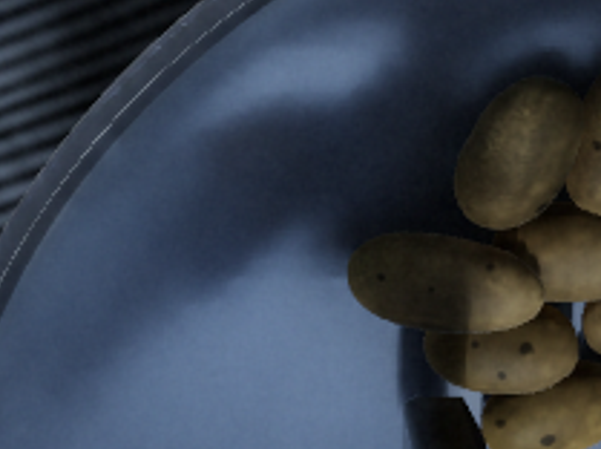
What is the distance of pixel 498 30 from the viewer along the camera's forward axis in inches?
6.06

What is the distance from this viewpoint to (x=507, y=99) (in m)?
0.15

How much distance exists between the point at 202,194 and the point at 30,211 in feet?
0.14

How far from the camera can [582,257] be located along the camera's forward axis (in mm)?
163

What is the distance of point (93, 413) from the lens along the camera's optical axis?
14.7cm

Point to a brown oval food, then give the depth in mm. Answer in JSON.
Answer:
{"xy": [547, 113], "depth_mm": 154}

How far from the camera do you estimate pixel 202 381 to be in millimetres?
165

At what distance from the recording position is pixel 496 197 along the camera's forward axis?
159 millimetres

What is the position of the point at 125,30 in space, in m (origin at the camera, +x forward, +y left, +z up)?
(0.175, 0.023, 0.025)

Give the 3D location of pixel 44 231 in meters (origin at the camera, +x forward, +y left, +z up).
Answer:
(0.105, 0.020, -0.001)

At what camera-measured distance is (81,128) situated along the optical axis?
0.10 metres

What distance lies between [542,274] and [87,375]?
5.8 centimetres

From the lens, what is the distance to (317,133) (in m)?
0.16
